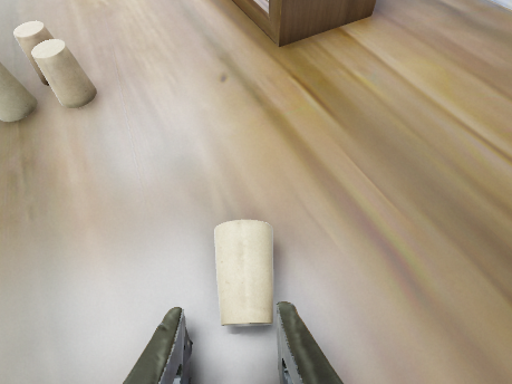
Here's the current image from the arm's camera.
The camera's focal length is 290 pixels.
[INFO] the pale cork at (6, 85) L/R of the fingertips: left
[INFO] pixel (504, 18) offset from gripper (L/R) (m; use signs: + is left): -0.180
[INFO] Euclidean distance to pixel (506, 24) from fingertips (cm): 24.2
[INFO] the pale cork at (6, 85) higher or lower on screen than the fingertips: higher
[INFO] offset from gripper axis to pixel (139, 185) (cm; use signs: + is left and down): [4.0, -1.7]
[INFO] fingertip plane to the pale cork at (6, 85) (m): 0.094
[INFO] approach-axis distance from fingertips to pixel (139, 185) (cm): 5.4
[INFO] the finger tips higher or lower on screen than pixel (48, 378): higher
